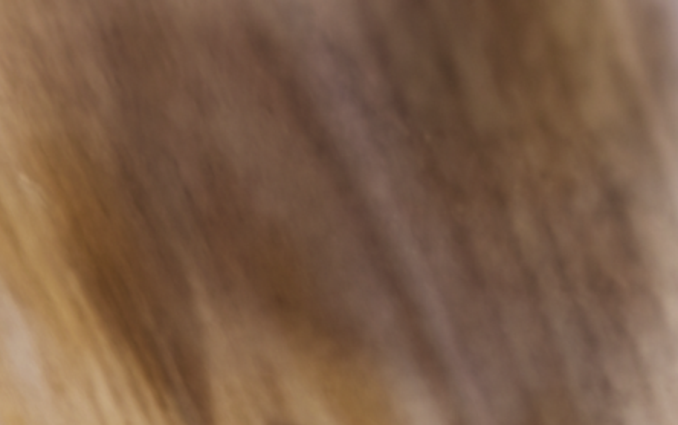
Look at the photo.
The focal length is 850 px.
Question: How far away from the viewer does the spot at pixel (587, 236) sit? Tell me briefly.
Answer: It's roughly 12.4 cm from the lens.

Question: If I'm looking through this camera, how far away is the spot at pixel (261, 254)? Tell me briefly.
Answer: Roughly 14.8 cm from the viewpoint.

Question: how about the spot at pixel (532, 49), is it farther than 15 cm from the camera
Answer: No

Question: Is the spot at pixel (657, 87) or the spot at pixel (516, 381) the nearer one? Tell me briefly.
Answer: That would be the spot at pixel (657, 87).

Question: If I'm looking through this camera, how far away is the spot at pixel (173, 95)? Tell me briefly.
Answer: 14.3 cm, roughly.

